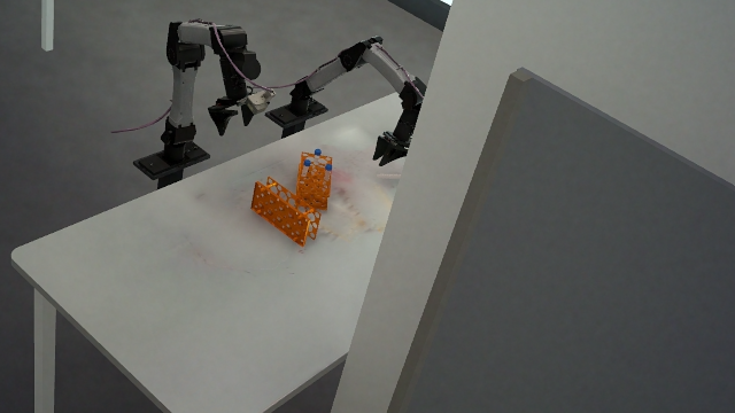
**Give me the depth of the orange rack at (271, 195).**
It's 2.57 m away.

**Okay, how far behind pixel (221, 60) does pixel (190, 145) sit?**
0.48 m behind.

**How far off is pixel (394, 142) from whoever took this picture?**
Its depth is about 2.78 m.

